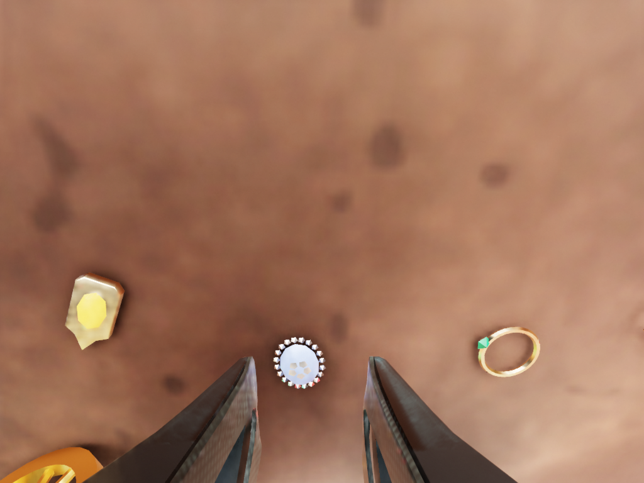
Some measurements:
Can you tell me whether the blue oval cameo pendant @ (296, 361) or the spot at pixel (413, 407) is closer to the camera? spot at pixel (413, 407)
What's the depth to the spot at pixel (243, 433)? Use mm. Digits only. 81
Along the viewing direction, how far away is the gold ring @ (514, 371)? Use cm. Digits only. 11.4
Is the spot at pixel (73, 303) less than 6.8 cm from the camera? No.
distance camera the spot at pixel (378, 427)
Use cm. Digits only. 6.7
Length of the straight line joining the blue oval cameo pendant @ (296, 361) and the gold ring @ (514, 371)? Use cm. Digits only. 6.9
